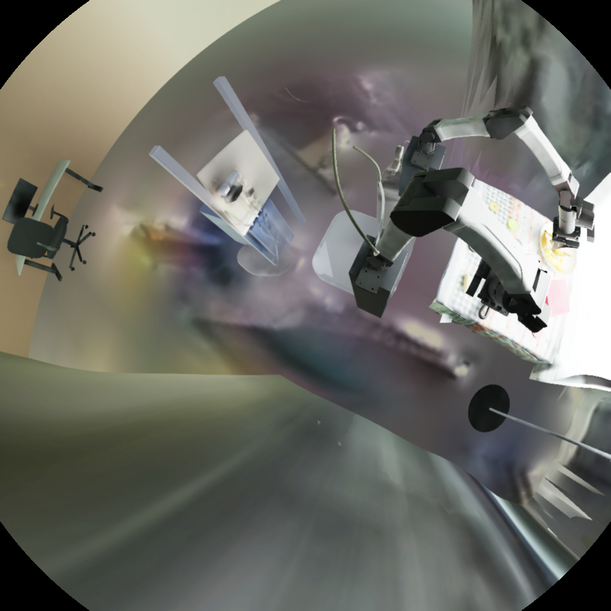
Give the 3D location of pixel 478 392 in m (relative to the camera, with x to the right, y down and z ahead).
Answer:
(1.010, 0.508, 1.213)

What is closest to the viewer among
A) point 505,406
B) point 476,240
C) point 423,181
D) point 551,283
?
point 476,240

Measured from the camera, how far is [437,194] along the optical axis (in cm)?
33.2

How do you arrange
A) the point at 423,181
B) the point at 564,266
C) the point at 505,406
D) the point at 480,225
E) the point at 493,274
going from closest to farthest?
the point at 480,225 → the point at 423,181 → the point at 493,274 → the point at 564,266 → the point at 505,406

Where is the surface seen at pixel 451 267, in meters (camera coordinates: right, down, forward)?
(0.444, -0.117, 0.693)

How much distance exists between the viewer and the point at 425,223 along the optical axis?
328 mm

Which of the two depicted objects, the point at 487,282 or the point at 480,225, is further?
the point at 487,282

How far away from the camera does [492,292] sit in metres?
0.444

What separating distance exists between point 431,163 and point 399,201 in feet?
2.046

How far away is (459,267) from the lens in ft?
2.253

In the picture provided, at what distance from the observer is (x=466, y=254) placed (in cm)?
68.6

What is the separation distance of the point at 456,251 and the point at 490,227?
1.532 feet

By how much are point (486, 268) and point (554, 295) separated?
32.0cm

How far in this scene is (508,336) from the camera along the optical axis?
611 mm

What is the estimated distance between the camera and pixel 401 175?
2.949 feet

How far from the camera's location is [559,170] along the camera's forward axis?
13.76 inches

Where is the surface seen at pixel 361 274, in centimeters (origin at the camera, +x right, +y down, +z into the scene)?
(16.3, -9.0, 73.7)

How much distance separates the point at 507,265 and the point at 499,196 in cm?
64.1

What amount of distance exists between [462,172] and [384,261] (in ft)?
1.126

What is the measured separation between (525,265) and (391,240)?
0.903ft

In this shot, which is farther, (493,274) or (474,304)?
(474,304)

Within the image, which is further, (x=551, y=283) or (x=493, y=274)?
(x=551, y=283)

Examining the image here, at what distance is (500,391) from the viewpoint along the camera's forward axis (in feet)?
3.849
